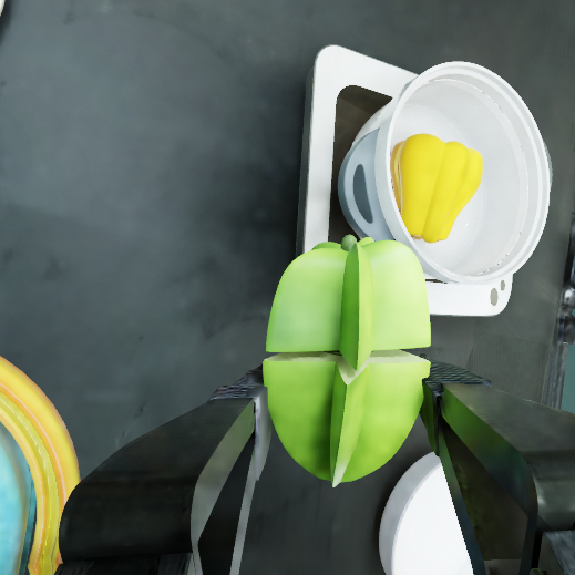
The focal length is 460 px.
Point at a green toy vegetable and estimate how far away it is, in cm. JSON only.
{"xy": [373, 306], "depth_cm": 12.4}
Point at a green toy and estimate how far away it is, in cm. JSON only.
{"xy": [337, 409], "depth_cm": 11.9}
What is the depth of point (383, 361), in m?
0.13
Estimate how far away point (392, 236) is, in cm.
22.2
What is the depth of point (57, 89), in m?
0.23
